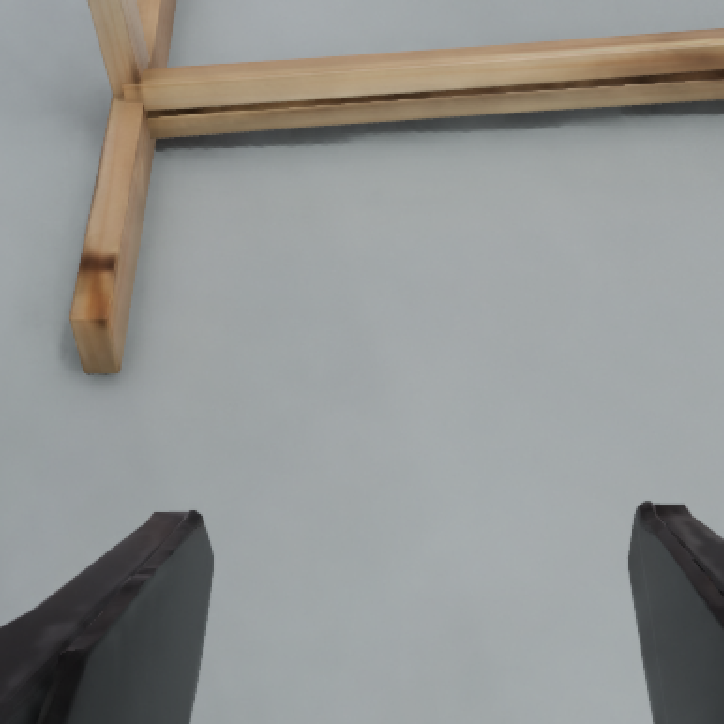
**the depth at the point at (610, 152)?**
0.492 m.

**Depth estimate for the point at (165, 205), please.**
0.488 m.

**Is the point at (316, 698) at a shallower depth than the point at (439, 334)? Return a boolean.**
True

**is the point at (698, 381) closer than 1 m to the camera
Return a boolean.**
True

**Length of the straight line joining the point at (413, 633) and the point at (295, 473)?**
0.071 m.

